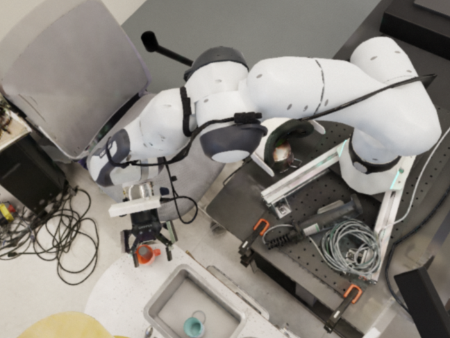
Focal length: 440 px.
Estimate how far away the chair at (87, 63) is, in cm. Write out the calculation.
Actual size ~ 43.3 cm
Edges: (32, 121), (122, 28)
Apparent size = sqrt((122 - 32)**2 + (121 - 28)**2) = 129 px
Distance from the camera = focal length * actual size / apparent size = 440 * 43.3 / 129 = 147.7 cm
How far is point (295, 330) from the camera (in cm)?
164.9
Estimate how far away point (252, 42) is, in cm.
237.5
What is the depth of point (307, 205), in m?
1.14
